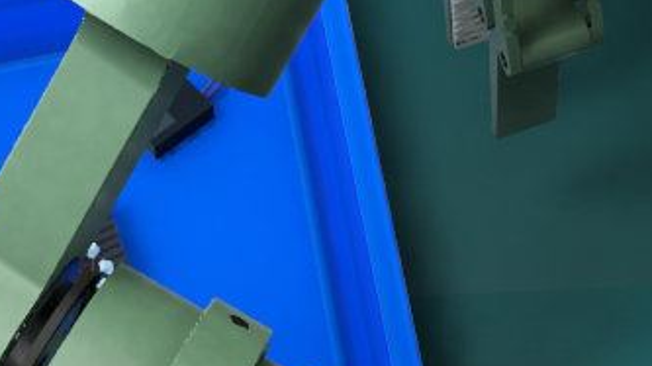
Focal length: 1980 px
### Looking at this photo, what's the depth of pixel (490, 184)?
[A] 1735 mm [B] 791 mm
[B] 791 mm

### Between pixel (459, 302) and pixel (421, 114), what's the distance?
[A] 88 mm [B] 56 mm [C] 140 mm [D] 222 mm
[A] 88 mm

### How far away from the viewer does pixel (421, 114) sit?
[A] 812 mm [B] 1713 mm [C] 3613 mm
[A] 812 mm

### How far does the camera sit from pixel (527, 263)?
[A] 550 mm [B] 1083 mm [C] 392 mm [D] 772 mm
[D] 772 mm

